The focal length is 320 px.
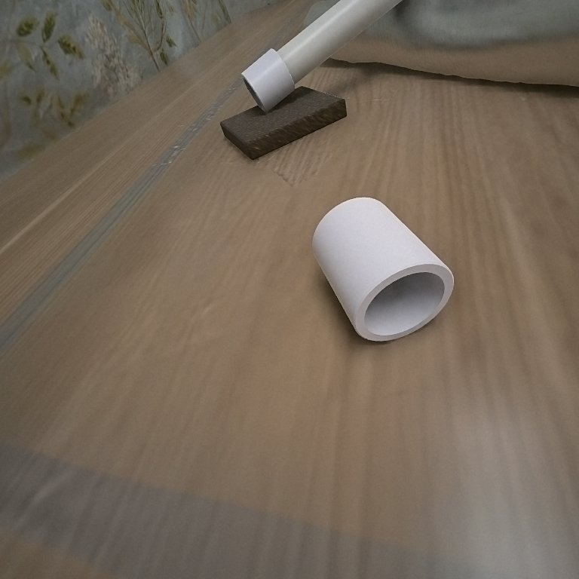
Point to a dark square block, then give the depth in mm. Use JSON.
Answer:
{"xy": [295, 111], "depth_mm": 252}

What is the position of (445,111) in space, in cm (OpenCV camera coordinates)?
(10.5, -11.9, 21.5)

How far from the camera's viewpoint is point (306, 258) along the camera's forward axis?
153mm

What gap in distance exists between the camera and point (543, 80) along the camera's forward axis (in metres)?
0.199

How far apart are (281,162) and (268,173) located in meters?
0.015

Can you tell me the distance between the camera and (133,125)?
0.416 metres

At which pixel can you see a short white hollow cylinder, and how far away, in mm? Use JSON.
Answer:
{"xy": [372, 257], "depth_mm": 95}

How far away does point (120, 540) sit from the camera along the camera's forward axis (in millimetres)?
93

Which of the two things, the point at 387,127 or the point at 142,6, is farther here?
the point at 142,6

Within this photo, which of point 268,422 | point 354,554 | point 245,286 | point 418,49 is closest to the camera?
point 354,554

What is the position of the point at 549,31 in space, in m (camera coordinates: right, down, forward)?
(0.144, -0.143, 0.178)

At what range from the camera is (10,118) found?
402 millimetres

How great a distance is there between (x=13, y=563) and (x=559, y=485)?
152mm

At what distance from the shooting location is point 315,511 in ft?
0.278

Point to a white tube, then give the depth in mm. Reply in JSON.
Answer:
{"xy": [327, 30], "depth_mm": 244}

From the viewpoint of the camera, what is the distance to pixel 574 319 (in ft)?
0.330

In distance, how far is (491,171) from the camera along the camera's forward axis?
0.160m

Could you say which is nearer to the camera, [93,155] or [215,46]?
[93,155]

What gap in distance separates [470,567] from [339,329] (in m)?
0.072

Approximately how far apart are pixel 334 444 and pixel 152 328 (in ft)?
0.321
